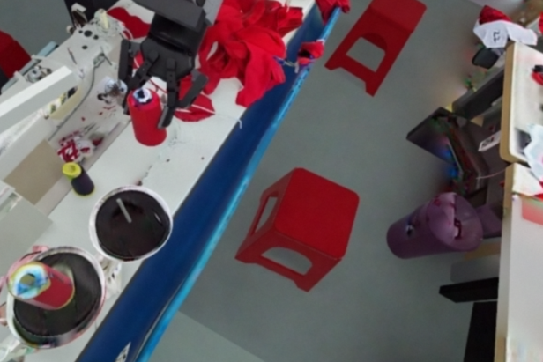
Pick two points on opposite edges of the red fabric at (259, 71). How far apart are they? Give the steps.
True size ~ 23.2 cm
Edge pixels: (258, 25), (261, 97)
Apparent size = sqrt((261 - 258)**2 + (97 - 25)**2) = 72 px
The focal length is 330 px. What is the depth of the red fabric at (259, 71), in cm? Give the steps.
Distance from the camera = focal length * true size / apparent size = 330 * 23.2 / 72 = 106.3 cm
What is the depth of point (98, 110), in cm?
87.8
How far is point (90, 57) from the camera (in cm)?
69.1
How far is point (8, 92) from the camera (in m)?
0.623
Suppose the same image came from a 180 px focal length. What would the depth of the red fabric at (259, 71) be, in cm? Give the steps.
Distance from the camera = focal length * true size / apparent size = 180 * 23.2 / 72 = 58.0 cm
